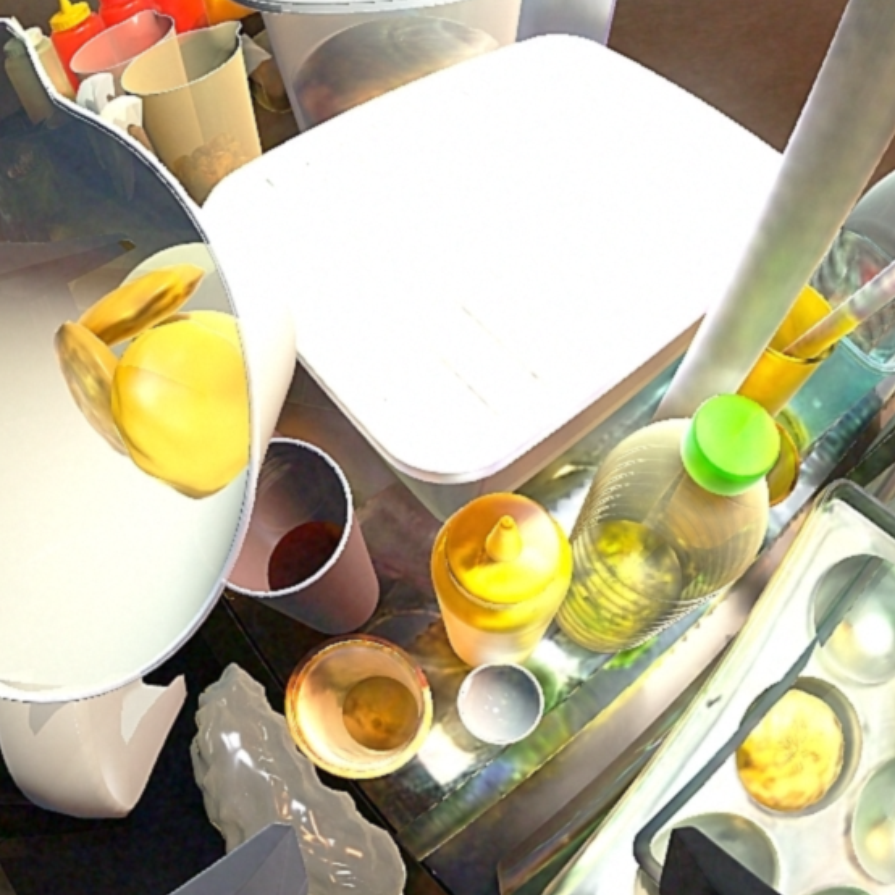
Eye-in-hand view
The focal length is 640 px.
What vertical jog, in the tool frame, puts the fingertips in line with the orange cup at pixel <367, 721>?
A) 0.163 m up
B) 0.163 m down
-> B)
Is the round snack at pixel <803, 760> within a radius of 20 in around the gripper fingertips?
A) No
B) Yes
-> B)
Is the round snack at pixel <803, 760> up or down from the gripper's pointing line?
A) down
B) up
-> A)
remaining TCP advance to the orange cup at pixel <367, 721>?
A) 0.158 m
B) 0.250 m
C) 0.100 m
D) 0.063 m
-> B)
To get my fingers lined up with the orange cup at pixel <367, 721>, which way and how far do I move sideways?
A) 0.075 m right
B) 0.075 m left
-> B)
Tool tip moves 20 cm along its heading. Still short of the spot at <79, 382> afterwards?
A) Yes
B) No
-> B)
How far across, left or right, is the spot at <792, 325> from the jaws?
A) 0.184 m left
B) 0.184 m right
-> B)
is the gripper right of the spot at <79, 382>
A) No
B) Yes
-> B)
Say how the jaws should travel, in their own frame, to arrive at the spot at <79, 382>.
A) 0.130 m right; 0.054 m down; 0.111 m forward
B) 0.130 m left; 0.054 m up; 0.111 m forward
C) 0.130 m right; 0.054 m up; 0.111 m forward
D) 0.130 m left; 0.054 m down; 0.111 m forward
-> B)
